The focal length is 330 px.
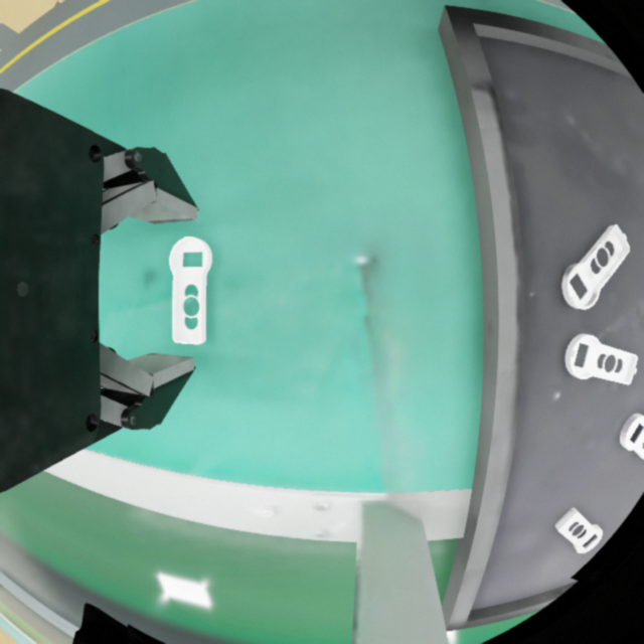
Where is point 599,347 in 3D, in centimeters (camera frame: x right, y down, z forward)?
(15.7, 1.5, 14.1)

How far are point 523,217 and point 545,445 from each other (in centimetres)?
12.7

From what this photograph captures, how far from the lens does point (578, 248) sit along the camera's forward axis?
13.9 centimetres

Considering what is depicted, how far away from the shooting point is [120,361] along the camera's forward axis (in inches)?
3.84

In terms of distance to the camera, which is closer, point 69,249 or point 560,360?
point 69,249

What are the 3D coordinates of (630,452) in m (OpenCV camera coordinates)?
(0.212, 0.090, 0.144)

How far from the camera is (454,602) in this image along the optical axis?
0.160 m

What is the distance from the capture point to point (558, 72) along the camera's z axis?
0.414ft

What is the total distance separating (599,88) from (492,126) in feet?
0.372

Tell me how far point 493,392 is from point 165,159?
182 mm

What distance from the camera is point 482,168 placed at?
136 mm

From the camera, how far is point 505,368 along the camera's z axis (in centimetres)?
14.0

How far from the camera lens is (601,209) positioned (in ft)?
0.440

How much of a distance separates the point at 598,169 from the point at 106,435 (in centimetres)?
27.2

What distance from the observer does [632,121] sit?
122mm

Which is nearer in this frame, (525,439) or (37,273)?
(37,273)

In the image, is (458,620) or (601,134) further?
(458,620)
